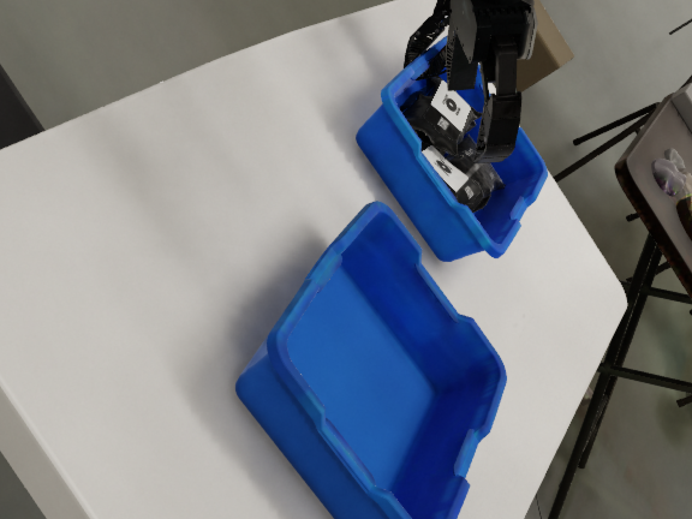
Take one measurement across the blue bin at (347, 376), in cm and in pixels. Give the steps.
Physical size ≈ 24.3 cm
Edges: (301, 286), (466, 494)
Apparent size = √((466 − 301)² + (494 − 286)²) = 265 px
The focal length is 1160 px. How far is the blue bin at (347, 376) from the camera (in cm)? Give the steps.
Distance from the camera = focal length × physical size / apparent size = 1160 × 24.3 / 265 = 106.4 cm
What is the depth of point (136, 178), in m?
1.024
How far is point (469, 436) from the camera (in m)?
1.119
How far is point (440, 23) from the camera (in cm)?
145.9
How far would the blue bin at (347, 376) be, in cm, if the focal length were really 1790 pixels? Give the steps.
Distance from the camera = focal length × physical size / apparent size = 1790 × 24.3 / 265 = 164.1 cm
